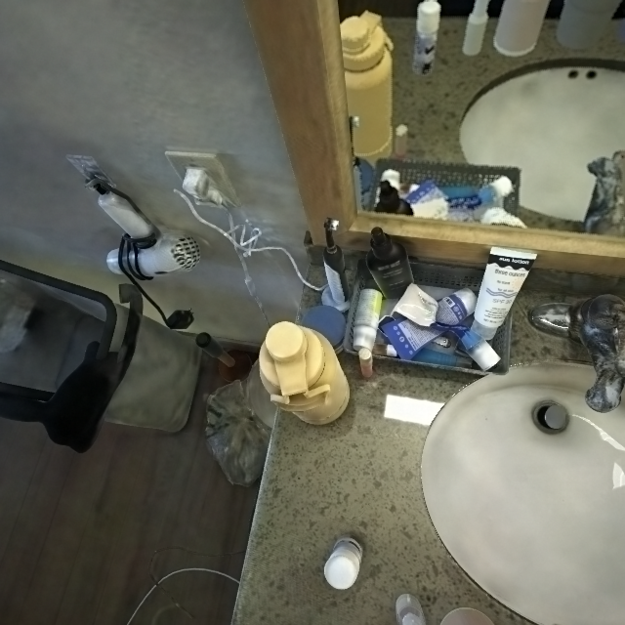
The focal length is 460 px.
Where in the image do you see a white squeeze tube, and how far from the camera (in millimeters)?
[507, 269], 624 millimeters

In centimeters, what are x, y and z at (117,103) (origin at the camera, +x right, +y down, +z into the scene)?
(-22.2, -23.8, 52.7)

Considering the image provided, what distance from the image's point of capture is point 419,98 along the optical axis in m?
0.425

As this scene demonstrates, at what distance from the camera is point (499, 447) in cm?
78.2

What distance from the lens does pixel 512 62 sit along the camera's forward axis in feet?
1.221

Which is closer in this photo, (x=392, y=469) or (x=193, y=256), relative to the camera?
(x=392, y=469)

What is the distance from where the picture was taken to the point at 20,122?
0.601m

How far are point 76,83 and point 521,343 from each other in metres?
0.673

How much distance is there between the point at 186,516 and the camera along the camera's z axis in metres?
1.471

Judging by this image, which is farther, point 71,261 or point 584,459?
point 71,261

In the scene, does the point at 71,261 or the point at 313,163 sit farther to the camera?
the point at 71,261

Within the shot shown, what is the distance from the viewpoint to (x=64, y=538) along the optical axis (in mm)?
1503

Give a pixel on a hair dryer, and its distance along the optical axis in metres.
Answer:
(143, 251), 0.807 metres

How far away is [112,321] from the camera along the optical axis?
1037 millimetres

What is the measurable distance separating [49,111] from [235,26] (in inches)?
11.98

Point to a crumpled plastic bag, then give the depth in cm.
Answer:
[226, 418], 147.0 cm

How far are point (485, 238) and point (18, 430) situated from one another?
1732 mm

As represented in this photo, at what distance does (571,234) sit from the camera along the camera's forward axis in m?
0.581

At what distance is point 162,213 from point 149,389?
660 mm

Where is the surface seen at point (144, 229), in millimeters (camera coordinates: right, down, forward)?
(-279, -138, 767)
